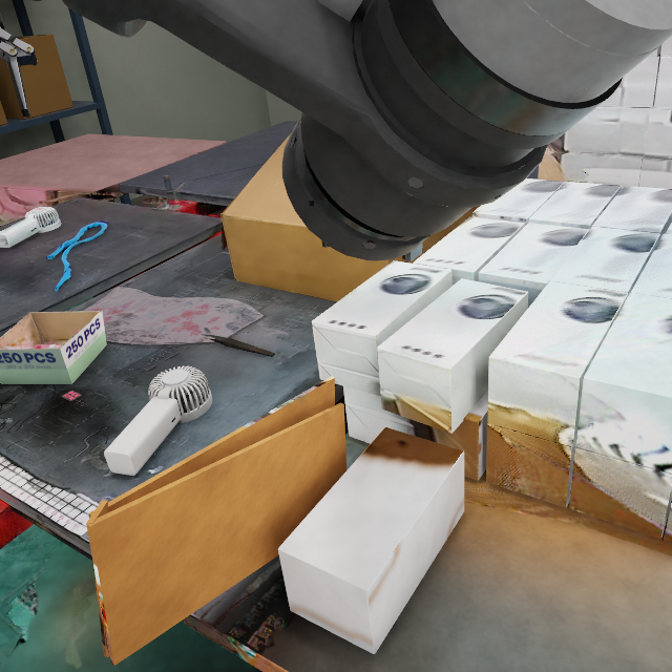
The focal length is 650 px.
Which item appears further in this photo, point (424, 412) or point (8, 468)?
point (8, 468)

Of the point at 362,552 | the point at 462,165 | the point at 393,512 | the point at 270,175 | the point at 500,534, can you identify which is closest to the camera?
the point at 462,165

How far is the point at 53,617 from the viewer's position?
4.835 ft

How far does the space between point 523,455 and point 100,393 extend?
0.459 metres

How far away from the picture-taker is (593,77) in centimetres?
17.1

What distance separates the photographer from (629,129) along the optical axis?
858mm

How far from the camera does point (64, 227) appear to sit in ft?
4.134

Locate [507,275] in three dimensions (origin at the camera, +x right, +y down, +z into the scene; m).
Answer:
(0.160, -0.056, 0.601)

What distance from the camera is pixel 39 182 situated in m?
1.980

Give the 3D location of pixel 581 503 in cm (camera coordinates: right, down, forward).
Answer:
(18.7, 12.7, 49.2)

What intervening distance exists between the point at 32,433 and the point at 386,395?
37.9cm

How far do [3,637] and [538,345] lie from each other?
57.78 inches

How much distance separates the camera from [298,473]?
1.499 ft

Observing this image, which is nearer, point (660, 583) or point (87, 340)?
point (660, 583)

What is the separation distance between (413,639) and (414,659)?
1.4cm

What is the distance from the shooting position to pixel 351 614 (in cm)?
40.4

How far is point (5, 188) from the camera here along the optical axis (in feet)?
6.408
